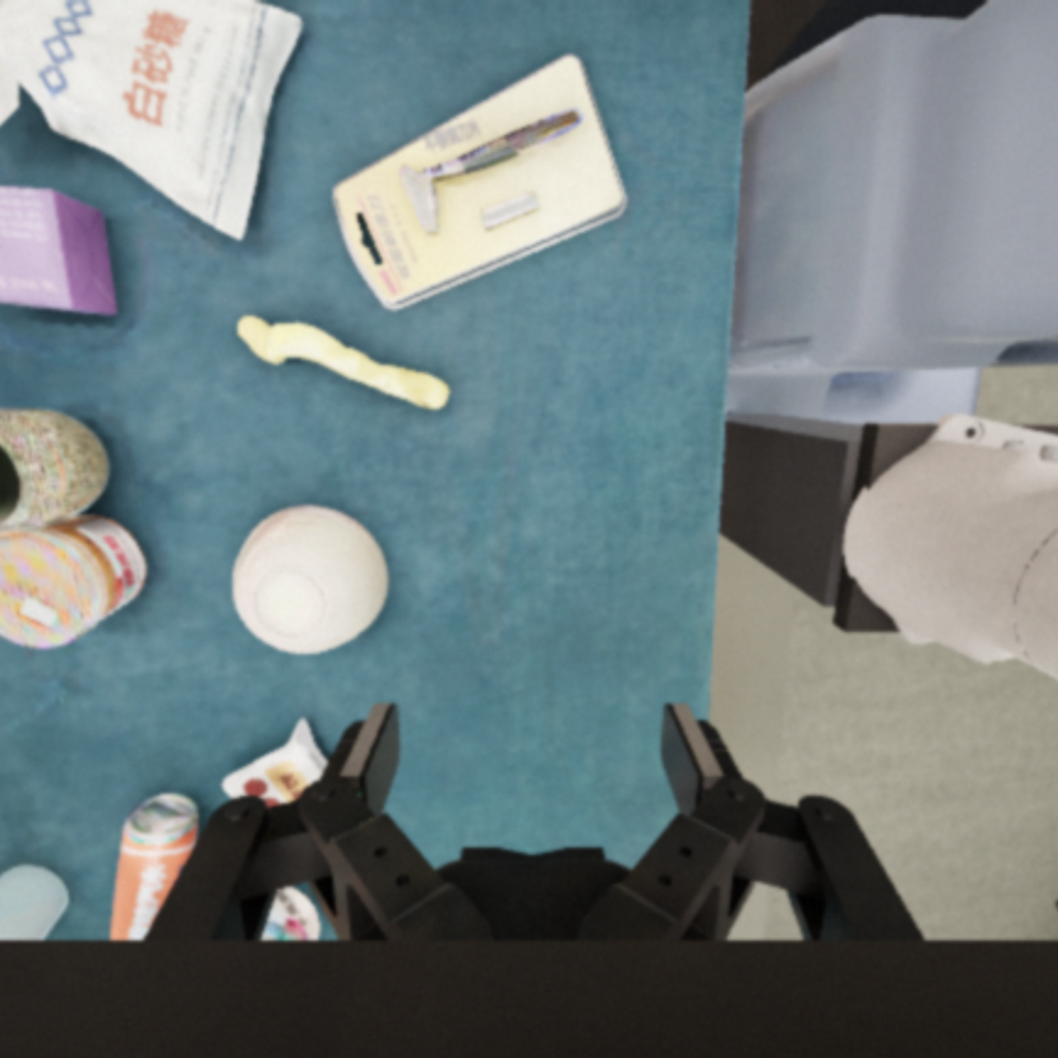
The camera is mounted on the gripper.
(1) How long is the razor?
Solution: around 18.9 centimeters
(2) Can you tell how far the purple box near (x=67, y=238) is from the camera?
Solution: around 35.9 centimeters
